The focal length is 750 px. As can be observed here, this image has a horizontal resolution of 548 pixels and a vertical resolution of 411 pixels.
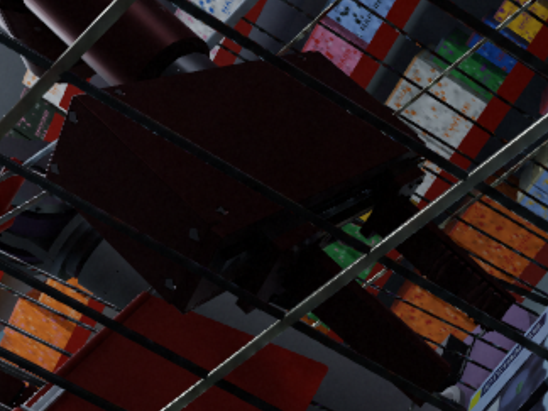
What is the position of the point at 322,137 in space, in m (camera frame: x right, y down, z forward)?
(0.023, -0.031, 0.349)

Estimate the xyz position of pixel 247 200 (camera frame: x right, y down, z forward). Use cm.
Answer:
(-0.9, -0.2, 29.2)

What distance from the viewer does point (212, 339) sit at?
0.605m

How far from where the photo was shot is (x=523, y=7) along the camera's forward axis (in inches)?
17.55

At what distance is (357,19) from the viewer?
1.892 meters

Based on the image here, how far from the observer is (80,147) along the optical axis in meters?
0.304

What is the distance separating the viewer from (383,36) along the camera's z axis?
184.5cm

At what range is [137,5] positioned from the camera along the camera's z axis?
36.8cm

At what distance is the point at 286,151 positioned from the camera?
1.077 feet

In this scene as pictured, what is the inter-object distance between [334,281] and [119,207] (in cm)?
13.7

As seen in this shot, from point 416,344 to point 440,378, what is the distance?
0.016 meters

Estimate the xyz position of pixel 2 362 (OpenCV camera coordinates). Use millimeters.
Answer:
(-177, 104, 544)

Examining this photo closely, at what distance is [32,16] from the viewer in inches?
16.77

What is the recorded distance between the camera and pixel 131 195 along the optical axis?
0.294 meters
